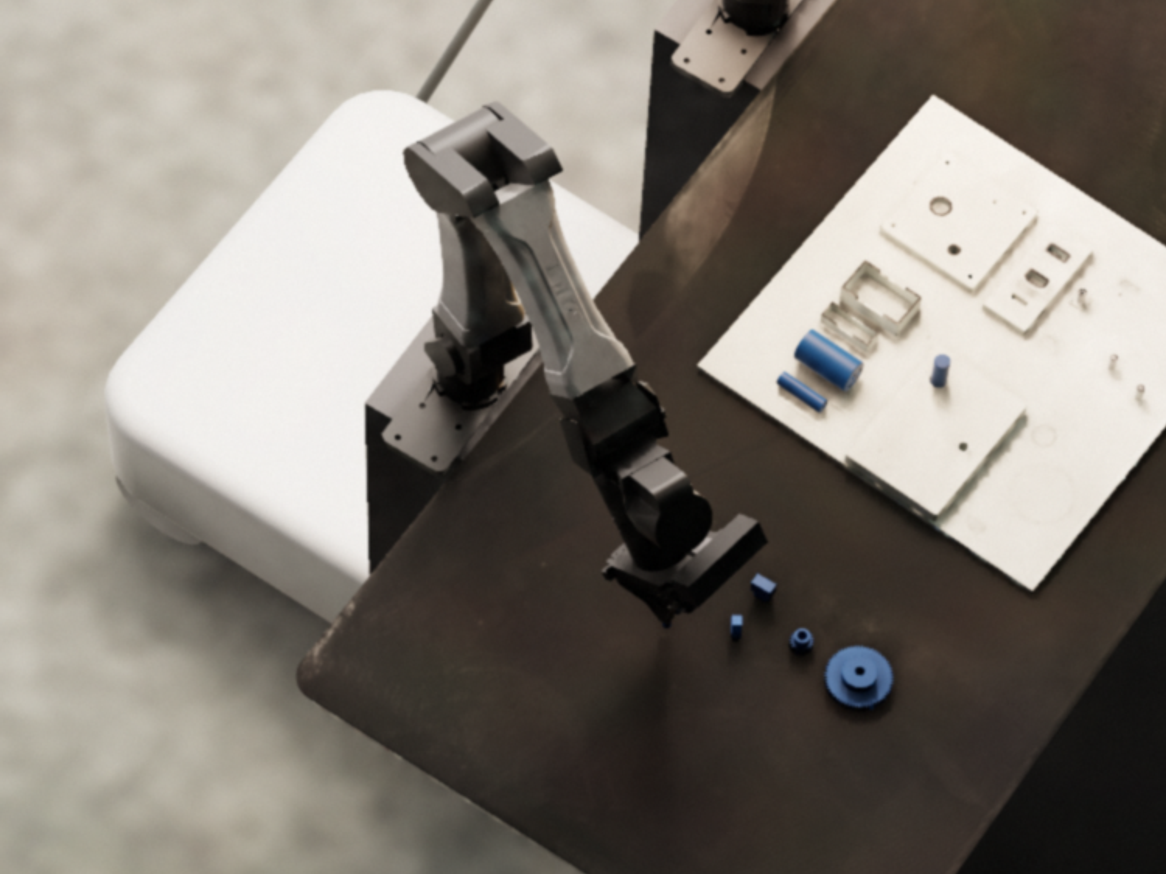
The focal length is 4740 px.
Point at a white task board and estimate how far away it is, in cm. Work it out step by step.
Pixel: (1061, 286)
Opposite edges: (816, 229), (1145, 451)
Size in the image = sqrt((1145 - 816)**2 + (451 - 229)**2) = 397 px
True size ~ 38.3 cm
Depth = focal length * true size / size in the image = 4740 * 38.3 / 397 = 457.3 cm
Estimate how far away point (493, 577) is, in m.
4.33
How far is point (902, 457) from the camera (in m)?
4.40
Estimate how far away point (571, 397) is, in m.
4.06
